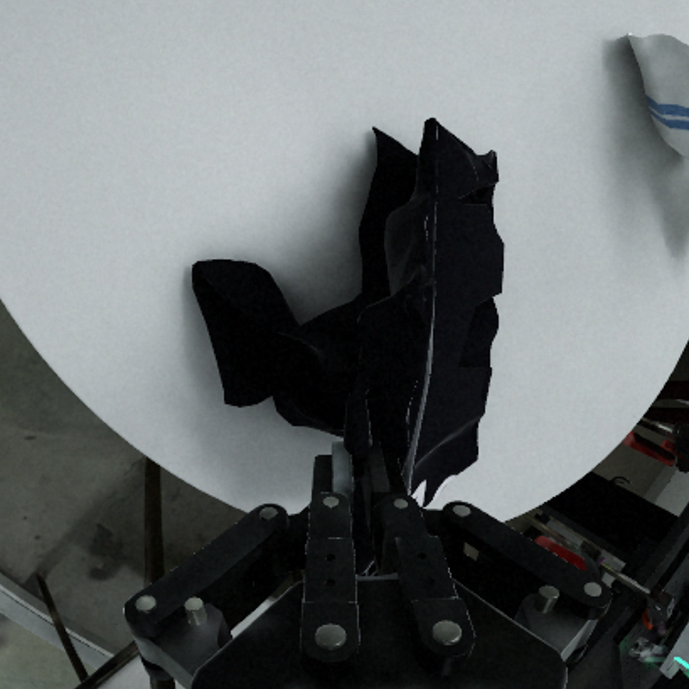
Say how far the black shirt located at (356, 363) is from the spot at pixel (245, 39). Use cm. Roughly is fine. Format: JSON

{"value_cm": 20}

What's the 3D distance the spot at pixel (435, 96) to the spot at pixel (63, 51)? Use cm. Roughly is fine. Format: JSON

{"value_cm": 23}

What's the distance between the spot at pixel (223, 290) and the spot at pixel (487, 550)? Use cm. Roughly is fine. Format: JSON

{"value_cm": 18}

The spot at pixel (245, 39) vs the spot at pixel (637, 76), which is nearer the lens? Format: JSON

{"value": "spot at pixel (245, 39)"}

is the spot at pixel (105, 117) behind the black shirt located at (356, 363) depth-wise
Format: JSON

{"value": false}

